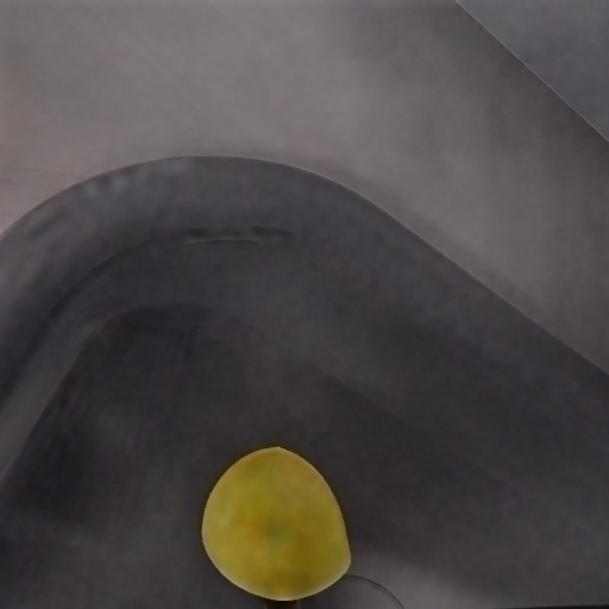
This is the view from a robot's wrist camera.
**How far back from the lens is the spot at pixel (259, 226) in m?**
0.087 meters

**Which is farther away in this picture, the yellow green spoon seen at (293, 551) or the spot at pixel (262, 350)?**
the spot at pixel (262, 350)

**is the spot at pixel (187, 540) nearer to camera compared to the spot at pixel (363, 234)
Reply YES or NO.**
NO

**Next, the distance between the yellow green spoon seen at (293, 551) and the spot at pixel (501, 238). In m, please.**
0.072 meters

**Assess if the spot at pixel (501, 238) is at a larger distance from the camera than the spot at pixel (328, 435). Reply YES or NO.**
NO

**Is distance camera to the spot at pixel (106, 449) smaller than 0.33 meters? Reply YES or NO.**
YES

